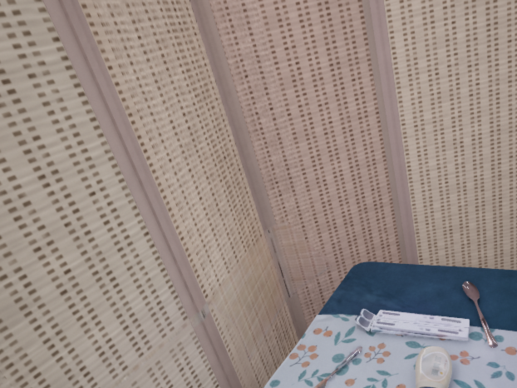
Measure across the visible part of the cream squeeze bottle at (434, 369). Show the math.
Real size: about 7.0 cm
Endpoints: (415, 365), (451, 374)
Size in pixels = sqrt((451 - 415)^2 + (374 - 365)^2) = 37 px
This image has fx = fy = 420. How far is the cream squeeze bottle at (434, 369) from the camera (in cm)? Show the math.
Distance = focal length * real size / size in pixels = 420 * 7.0 / 37 = 79.5 cm
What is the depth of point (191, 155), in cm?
94.8
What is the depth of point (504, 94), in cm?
126.4
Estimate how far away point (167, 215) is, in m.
0.85
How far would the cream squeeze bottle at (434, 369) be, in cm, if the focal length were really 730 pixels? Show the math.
Distance = focal length * real size / size in pixels = 730 * 7.0 / 37 = 138.1 cm
